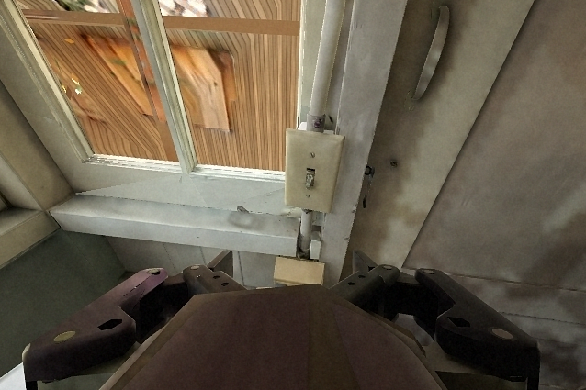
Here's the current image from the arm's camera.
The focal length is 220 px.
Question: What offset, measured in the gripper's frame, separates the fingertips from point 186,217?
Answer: 7.4 inches to the left, then 0.1 inches up, then 8.3 inches forward

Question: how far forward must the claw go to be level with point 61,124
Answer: Approximately 7.1 inches

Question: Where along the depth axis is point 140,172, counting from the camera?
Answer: Approximately 14.9 inches

